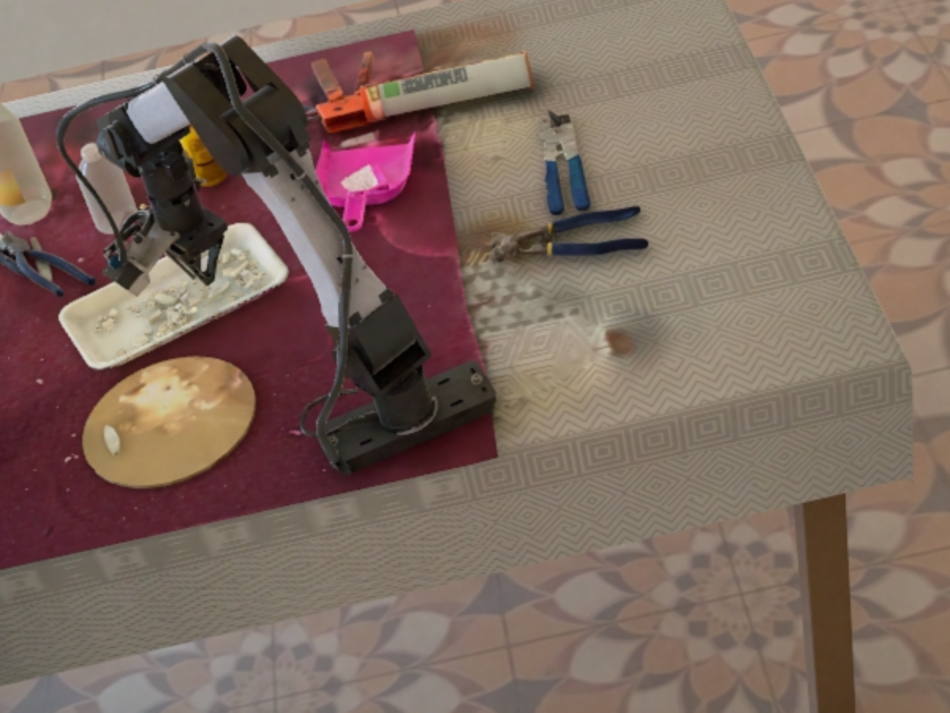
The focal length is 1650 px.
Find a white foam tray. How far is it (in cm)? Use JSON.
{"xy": [90, 343], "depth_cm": 205.6}
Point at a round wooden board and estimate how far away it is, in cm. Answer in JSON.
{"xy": [184, 419], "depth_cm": 192.6}
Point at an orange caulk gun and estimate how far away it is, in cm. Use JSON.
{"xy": [364, 98], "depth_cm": 229.8}
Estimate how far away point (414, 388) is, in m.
1.794
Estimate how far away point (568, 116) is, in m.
2.256
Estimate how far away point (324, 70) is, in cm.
239.8
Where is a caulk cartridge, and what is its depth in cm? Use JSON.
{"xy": [481, 81], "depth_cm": 230.0}
